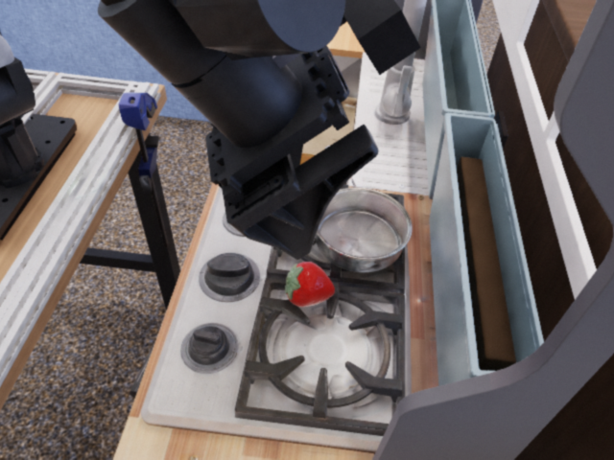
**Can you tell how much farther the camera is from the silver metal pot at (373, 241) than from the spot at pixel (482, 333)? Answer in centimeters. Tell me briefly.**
19.1 centimetres more distance.

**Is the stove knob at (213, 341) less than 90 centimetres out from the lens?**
Yep.

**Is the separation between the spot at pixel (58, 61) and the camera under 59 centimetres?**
Nope.

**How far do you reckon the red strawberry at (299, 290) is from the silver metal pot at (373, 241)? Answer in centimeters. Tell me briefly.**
Somewhere around 11.5 centimetres.

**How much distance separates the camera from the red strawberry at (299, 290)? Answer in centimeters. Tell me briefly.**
45.2 centimetres or so.

